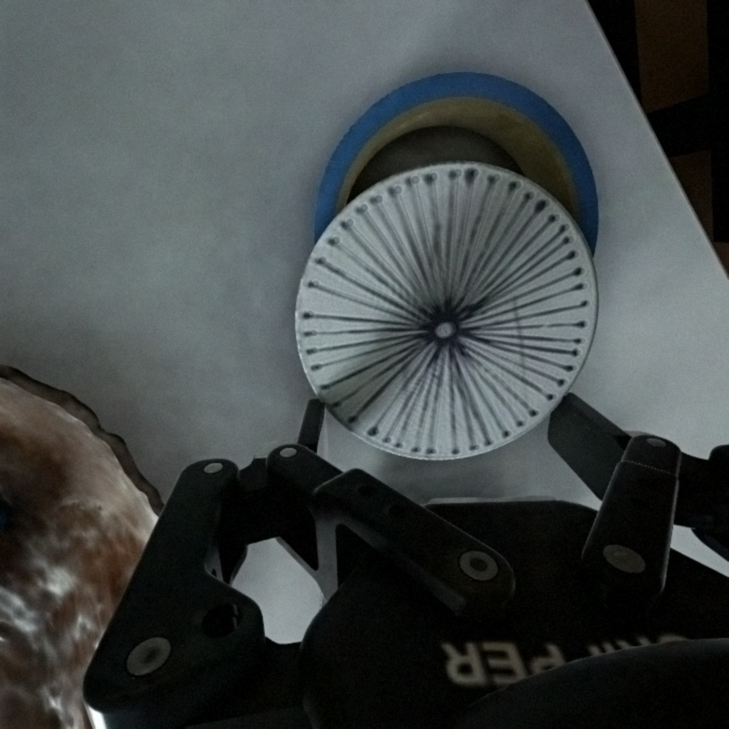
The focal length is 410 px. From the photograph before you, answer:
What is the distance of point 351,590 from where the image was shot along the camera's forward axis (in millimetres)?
71

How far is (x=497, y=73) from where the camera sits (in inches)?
5.70

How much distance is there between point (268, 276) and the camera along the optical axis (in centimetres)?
16.5

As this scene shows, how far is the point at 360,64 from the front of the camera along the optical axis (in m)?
0.143

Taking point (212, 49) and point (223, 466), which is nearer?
point (223, 466)

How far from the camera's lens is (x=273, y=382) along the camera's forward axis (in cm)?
18.0

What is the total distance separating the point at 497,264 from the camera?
0.432 feet

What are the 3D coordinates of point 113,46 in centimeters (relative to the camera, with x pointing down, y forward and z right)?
(-10.8, 13.9, -8.5)

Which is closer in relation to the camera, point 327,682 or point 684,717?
point 684,717

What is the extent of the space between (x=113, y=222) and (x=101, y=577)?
0.151 metres

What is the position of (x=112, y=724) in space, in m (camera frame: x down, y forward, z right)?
(0.047, 0.054, -0.033)

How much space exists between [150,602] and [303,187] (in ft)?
0.453

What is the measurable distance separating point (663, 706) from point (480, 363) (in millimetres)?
116

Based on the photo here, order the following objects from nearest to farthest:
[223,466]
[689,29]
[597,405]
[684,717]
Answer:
[684,717] → [223,466] → [597,405] → [689,29]

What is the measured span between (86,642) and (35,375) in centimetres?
12.5

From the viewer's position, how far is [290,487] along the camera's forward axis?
9.8cm

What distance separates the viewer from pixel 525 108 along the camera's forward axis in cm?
12.5
